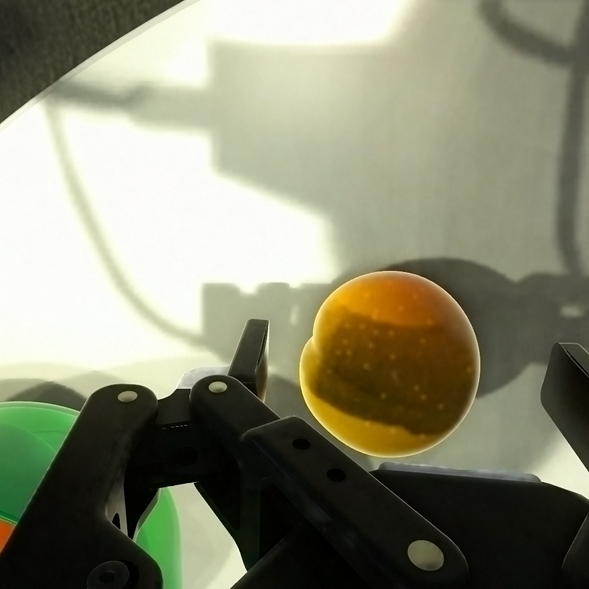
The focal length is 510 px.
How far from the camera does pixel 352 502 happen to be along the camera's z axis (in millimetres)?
76

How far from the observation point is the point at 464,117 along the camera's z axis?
6.63 inches

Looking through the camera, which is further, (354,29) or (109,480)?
(354,29)

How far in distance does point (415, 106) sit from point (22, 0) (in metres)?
0.92

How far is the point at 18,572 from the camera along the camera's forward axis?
6.8 cm

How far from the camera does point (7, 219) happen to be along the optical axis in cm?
19.1

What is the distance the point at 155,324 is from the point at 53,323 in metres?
0.04

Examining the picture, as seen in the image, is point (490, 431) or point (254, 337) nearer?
point (254, 337)

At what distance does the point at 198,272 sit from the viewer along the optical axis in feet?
0.64

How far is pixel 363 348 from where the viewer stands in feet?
0.49

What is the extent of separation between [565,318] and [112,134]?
7.05 inches

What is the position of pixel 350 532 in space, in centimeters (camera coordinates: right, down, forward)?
(0.8, 3.4, 7.2)

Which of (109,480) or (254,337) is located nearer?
(109,480)

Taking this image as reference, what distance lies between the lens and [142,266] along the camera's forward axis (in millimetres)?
195

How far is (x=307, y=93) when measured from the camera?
168 mm

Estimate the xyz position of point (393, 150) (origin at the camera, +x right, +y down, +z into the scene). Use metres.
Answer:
(0.034, -0.049, 0.174)

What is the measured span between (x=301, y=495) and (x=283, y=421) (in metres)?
0.02
